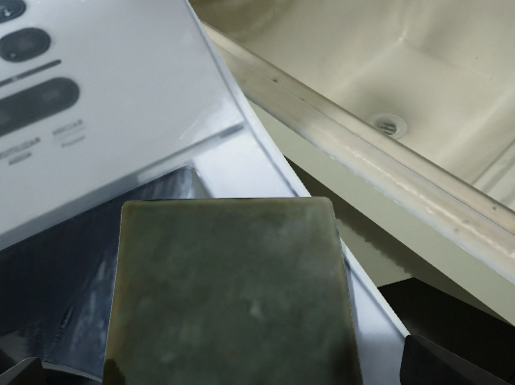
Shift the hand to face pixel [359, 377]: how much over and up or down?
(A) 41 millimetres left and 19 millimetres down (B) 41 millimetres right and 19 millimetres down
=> B
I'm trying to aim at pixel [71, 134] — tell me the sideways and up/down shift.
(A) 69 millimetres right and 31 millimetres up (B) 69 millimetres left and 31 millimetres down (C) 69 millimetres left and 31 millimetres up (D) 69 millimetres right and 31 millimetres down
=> C
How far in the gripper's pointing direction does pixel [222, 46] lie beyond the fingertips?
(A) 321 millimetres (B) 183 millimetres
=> A
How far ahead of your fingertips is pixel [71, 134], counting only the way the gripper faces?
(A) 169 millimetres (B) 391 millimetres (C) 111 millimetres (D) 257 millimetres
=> C
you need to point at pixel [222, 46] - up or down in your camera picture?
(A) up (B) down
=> A
